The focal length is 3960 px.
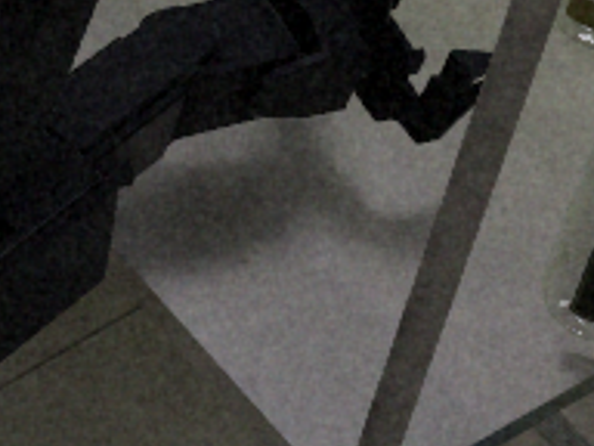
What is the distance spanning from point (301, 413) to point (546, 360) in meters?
0.171

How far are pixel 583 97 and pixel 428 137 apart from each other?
202mm

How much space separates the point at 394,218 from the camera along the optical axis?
257.8 cm

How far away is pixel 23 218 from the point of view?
2.265 m

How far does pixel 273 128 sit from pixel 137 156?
0.760 feet

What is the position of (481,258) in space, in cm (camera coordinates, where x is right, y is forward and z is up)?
(11.9, 257.1, -2.3)

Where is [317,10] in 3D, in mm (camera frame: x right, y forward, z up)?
(12, 2459, 131)

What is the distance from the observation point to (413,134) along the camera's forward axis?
2.508 metres

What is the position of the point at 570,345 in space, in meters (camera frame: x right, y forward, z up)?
(0.176, 2.541, -0.078)

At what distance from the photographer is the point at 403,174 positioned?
8.538 ft

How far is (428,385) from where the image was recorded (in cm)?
250.0

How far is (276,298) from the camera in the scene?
8.267 ft

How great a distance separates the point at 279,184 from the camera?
2578mm

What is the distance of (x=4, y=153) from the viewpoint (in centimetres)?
220.2

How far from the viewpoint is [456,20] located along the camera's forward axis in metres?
2.696
